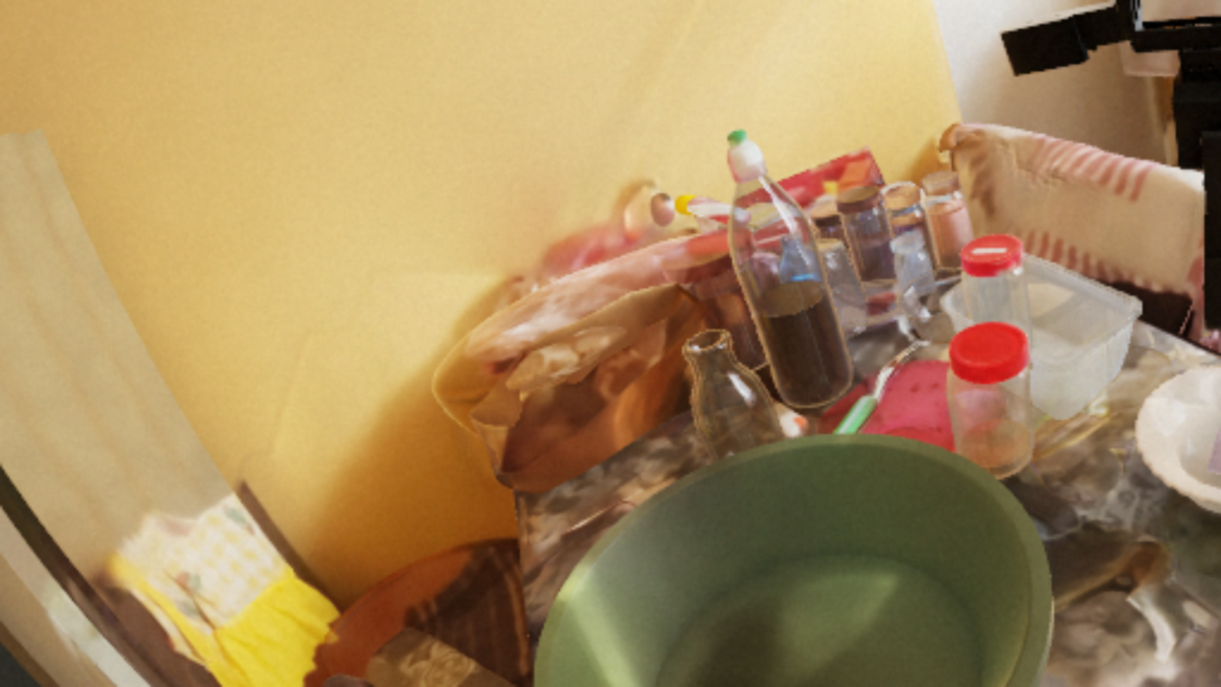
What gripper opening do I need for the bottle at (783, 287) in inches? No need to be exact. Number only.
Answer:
3
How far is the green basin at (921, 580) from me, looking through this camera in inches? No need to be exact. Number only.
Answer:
16
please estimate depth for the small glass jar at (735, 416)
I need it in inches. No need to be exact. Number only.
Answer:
21
